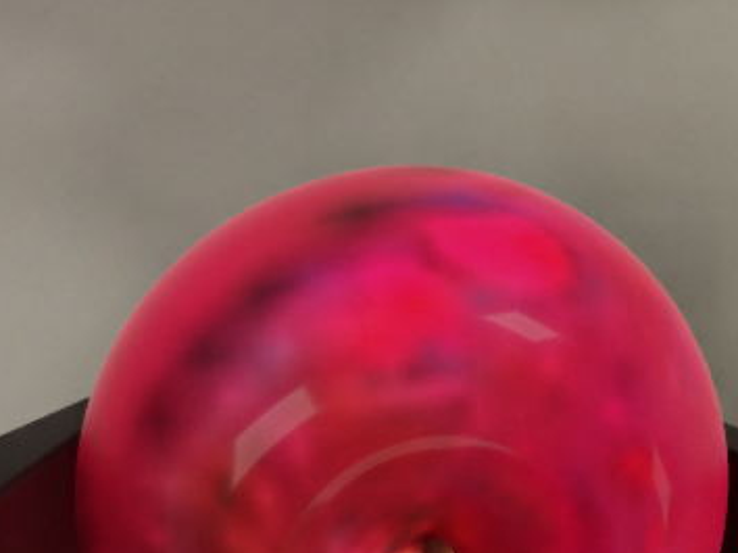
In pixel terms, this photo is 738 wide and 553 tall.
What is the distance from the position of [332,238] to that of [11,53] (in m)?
0.118

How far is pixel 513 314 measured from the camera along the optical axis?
0.069m

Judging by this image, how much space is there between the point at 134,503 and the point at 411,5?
0.126 meters

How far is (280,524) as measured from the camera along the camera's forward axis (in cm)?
6.7

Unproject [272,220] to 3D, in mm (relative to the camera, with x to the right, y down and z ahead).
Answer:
(-10, -6, 80)

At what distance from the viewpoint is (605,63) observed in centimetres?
16.6

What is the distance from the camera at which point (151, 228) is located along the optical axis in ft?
0.519

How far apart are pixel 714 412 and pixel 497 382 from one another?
0.029 m

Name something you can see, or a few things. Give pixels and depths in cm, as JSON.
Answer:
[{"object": "red apple", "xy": [353, 518], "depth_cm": 6.9}]

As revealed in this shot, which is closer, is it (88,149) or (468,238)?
(468,238)

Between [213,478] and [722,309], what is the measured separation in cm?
14.4

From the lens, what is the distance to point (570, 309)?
7.1cm

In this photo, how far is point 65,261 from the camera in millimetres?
157

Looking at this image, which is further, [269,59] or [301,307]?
[269,59]

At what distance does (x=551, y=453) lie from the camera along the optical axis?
6.9 cm

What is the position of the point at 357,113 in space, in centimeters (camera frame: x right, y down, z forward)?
(-0.2, -3.4, 16.1)

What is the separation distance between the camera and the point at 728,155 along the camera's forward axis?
17.0 centimetres
